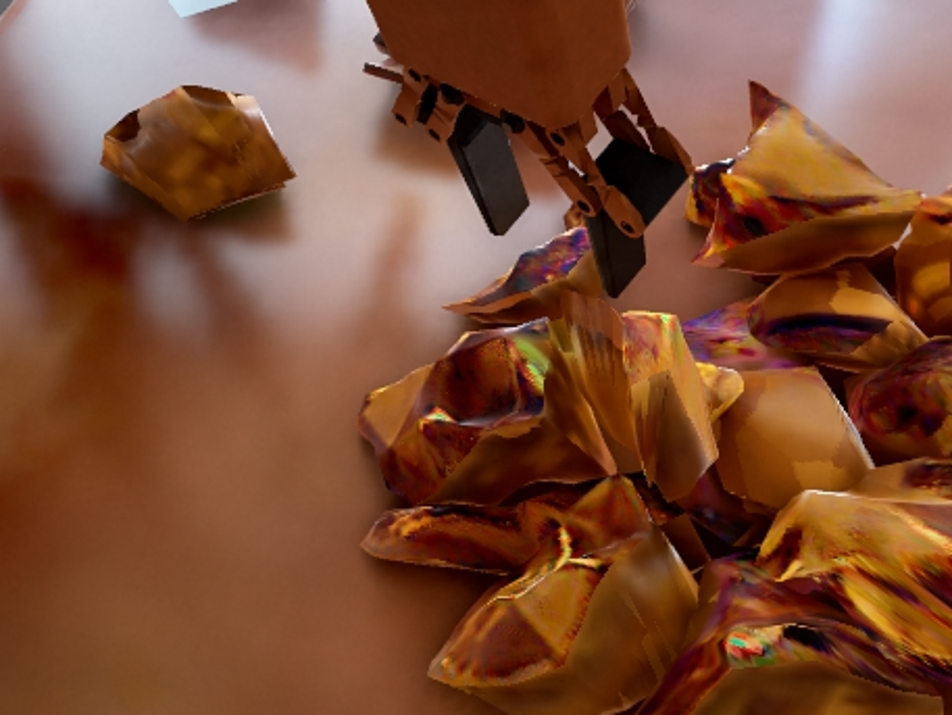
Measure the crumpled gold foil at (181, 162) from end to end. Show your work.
Physical size: about 7.9 cm
Endpoints: (135, 187), (266, 119)
Size in the image = sqrt((266 - 135)^2 + (187 - 119)^2) = 148 px
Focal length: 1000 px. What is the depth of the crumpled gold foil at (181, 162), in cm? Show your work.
Distance from the camera = focal length * physical size / size in the image = 1000 * 7.9 / 148 = 53.4 cm
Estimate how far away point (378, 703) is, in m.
0.34
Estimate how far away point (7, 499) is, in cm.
40.8
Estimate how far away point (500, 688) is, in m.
0.32
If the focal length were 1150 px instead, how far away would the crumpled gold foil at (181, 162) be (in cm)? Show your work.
Distance from the camera = focal length * physical size / size in the image = 1150 * 7.9 / 148 = 61.4 cm
